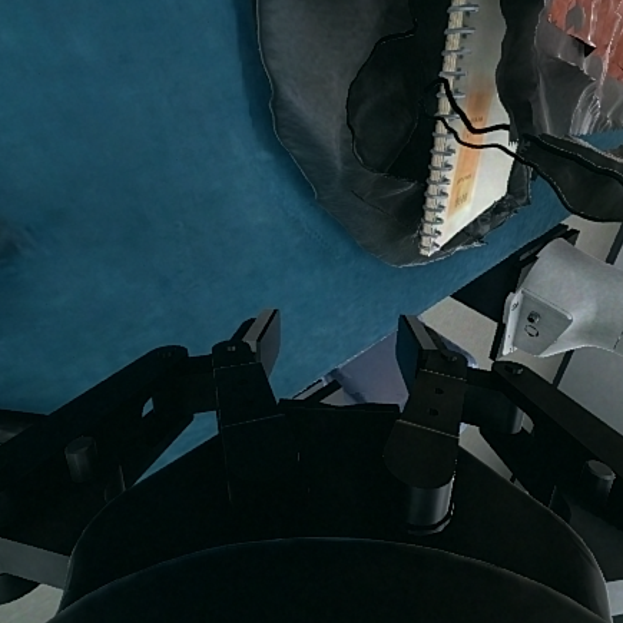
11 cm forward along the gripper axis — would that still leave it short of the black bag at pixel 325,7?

No.

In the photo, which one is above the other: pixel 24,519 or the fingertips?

The fingertips.

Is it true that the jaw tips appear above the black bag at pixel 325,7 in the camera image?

No.

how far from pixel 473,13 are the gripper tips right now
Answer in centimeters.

Approx. 18.4 cm.

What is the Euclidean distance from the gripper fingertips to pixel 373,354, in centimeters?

Approx. 42.5 cm.

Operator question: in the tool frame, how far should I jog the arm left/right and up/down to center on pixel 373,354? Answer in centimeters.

Right: 5.6 cm and down: 20.2 cm.

